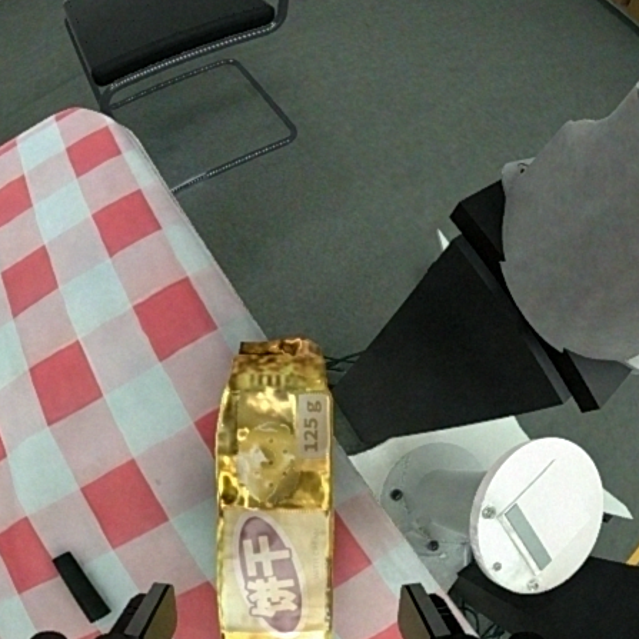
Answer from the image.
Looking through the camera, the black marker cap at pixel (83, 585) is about 17.6 cm away.
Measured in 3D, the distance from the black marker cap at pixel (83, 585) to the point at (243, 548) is 11.1 cm.
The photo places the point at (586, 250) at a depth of 19.5 cm.
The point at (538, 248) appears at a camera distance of 22.9 cm.
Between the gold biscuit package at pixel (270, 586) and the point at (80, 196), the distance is 27.9 cm.
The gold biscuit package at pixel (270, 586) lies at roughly 15.8 cm from the camera.
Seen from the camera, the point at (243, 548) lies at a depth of 16.2 cm.
